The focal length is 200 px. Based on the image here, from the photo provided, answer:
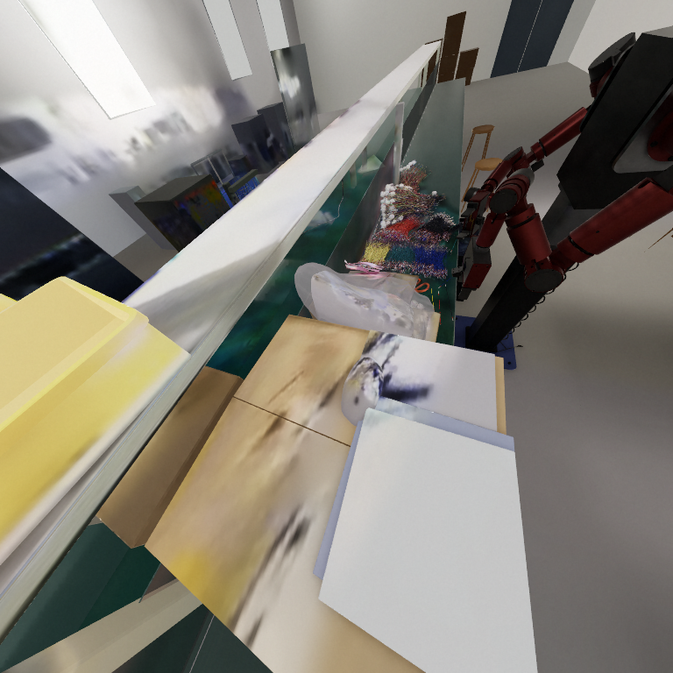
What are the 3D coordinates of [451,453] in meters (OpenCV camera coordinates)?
(0.143, 0.145, 0.243)

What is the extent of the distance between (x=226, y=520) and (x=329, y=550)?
14.3 cm

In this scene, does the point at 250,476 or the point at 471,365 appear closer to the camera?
the point at 250,476

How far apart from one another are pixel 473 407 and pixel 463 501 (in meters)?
0.12

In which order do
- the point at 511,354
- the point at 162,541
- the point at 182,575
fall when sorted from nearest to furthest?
the point at 182,575
the point at 162,541
the point at 511,354

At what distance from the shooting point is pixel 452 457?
0.788ft

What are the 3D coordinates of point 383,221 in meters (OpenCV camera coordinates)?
(0.284, -0.697, 1.185)

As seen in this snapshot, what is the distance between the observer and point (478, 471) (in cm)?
22.9

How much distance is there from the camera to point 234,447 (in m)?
0.30

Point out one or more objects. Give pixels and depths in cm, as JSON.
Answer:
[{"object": "flat rectangular slab", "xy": [509, 443], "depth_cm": 24.3}]

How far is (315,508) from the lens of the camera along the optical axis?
0.810ft

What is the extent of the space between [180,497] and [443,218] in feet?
4.86

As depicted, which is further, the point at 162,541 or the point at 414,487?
the point at 162,541

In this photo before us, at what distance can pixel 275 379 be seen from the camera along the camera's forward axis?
0.36m

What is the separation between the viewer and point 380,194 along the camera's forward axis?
47.57 inches

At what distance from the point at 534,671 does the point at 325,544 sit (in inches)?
7.29

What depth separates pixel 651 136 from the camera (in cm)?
47.8

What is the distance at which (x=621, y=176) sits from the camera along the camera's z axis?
0.57 m
